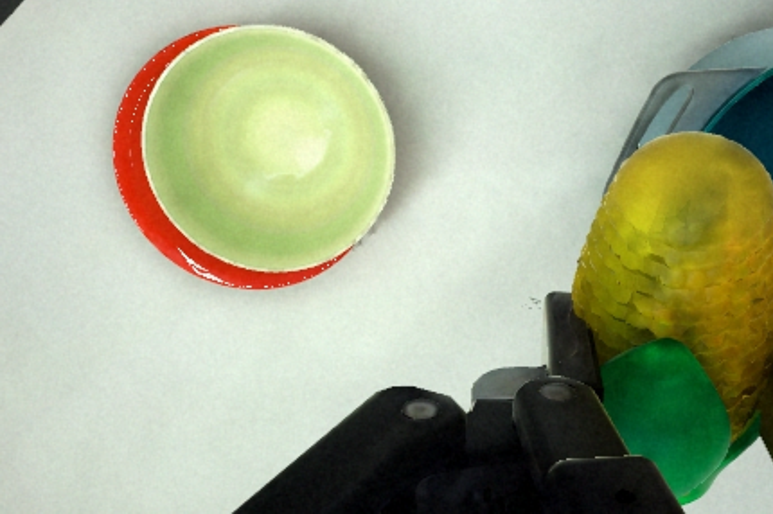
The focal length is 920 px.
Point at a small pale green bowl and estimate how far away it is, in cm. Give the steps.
Pixel: (275, 135)
Opposite edges: (142, 148), (395, 148)
Span in pixels = 395 - 142 = 253 px
Physical span ≈ 8.2 cm
Depth = focal length · physical span / span in pixels = 920 · 8.2 / 253 = 29.8 cm
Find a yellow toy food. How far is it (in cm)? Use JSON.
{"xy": [693, 383], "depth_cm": 13.9}
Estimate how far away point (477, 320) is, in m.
0.35
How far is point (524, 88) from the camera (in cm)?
32.8
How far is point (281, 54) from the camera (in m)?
0.31
